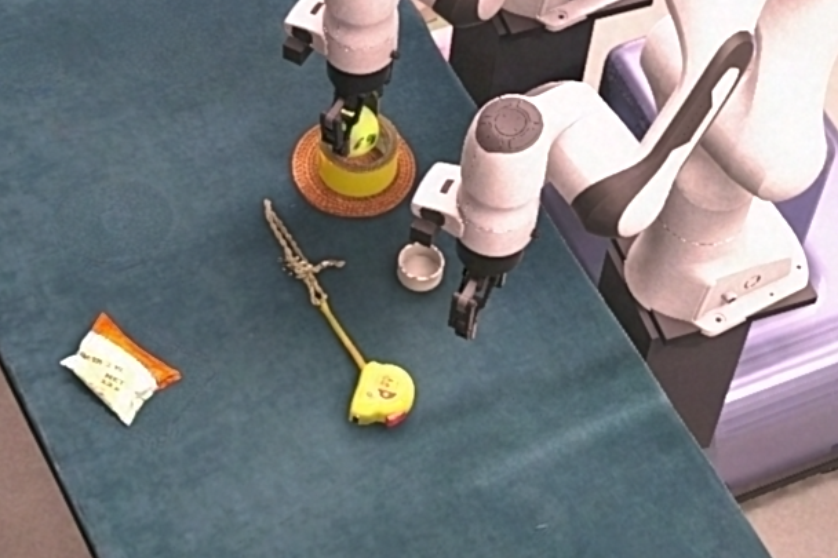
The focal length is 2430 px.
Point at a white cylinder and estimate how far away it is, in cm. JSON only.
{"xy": [423, 274], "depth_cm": 296.9}
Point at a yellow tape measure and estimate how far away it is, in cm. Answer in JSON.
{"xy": [386, 405], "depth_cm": 283.0}
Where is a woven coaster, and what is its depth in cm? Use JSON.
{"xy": [303, 163], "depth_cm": 305.1}
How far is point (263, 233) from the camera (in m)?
2.997
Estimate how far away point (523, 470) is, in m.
2.830
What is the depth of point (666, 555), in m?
2.776
